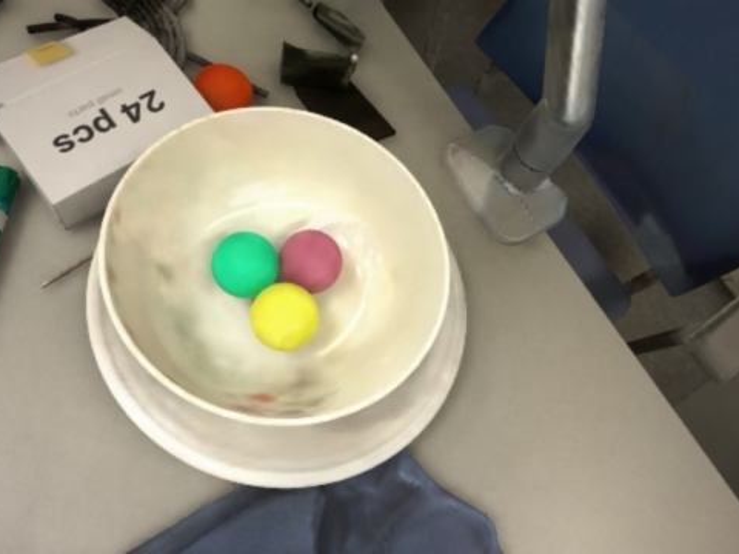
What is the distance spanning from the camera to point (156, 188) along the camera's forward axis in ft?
0.90

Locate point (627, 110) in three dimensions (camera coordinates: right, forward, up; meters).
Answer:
(0.349, 0.724, 0.227)

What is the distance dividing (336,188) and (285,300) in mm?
91

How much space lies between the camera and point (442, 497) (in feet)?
0.98

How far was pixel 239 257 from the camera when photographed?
279 mm

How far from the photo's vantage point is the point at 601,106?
2.444 ft

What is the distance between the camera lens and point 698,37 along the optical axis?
2.144 feet

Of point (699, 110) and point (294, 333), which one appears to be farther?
point (699, 110)

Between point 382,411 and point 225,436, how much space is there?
91 millimetres

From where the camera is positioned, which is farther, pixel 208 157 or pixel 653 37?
pixel 653 37

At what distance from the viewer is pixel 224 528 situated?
9.95 inches

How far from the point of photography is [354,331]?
1.029 ft

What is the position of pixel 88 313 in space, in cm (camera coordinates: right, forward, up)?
(-15.2, 26.8, -2.0)

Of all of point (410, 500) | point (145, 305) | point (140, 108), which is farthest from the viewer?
point (140, 108)

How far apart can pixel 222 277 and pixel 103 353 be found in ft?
0.24

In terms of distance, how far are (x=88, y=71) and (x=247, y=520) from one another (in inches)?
11.36

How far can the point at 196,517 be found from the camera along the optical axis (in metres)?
0.26
